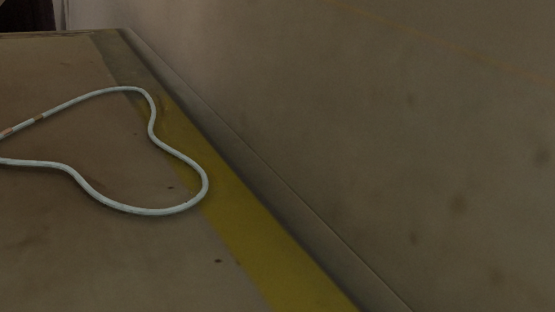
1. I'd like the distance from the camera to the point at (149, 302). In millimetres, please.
278 millimetres
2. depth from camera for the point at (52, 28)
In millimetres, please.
1401 millimetres
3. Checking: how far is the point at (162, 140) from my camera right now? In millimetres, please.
453 millimetres
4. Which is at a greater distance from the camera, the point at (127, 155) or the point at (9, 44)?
the point at (9, 44)
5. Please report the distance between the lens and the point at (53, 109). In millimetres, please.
482 millimetres
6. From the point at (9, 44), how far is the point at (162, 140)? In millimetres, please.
345 millimetres
